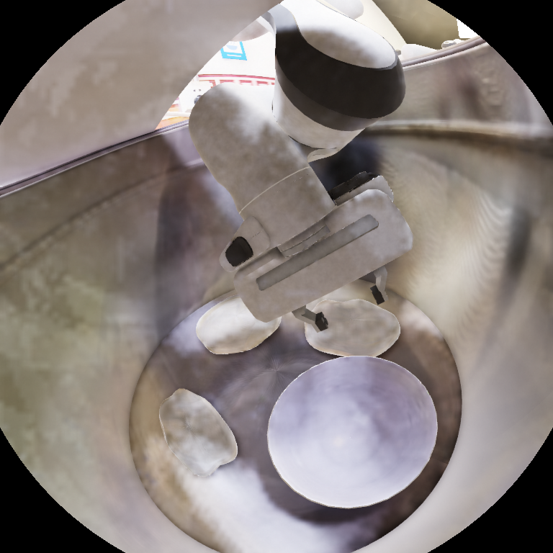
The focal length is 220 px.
**Question:** What distance is the flat oblong slab at column 183, row 420 from the camera at, in meters? Reply in plain English.
**Answer:** The flat oblong slab at column 183, row 420 lies at roughly 0.199 metres from the camera.

**Question:** Depth of the bowl at column 353, row 435 from the viewer, in meters? Reply in plain English.
**Answer:** The camera is separated from the bowl at column 353, row 435 by 0.165 metres.

**Question:** I'd like to know the distance between the bowl at column 353, row 435 and the point at column 228, row 78. (Unit: meters) Reply in plain English.
**Answer:** Measured point to point, the bowl at column 353, row 435 and the point at column 228, row 78 are 0.862 metres apart.

